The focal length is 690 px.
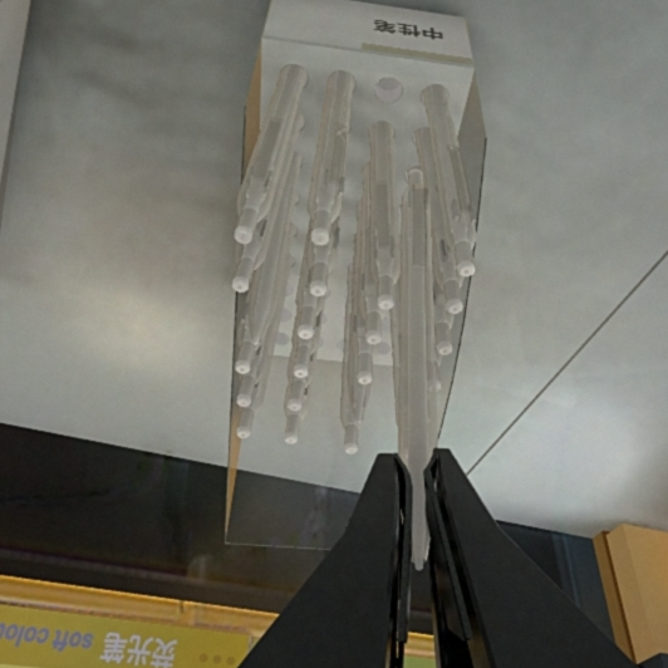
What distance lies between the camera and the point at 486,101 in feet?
0.956

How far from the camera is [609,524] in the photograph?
1.877 feet

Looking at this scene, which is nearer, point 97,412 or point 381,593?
point 381,593

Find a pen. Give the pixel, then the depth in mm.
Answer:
(327, 197), 183 mm

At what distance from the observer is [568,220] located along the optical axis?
0.337m

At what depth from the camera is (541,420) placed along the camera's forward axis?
46.6 cm

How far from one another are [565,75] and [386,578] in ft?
0.816

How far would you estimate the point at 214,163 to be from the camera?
325 millimetres

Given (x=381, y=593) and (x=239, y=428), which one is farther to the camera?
(x=239, y=428)

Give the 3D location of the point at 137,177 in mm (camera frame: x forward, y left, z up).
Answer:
(334, 93, 75)

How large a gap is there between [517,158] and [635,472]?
0.307 meters

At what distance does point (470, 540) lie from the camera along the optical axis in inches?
4.18

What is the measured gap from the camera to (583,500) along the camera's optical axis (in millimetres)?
544

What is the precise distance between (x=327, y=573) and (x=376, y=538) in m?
0.012

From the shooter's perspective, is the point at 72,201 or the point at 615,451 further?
the point at 615,451

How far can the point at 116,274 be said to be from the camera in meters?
0.382

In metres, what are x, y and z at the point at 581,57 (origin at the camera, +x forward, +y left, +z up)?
(0.274, -0.103, 0.115)
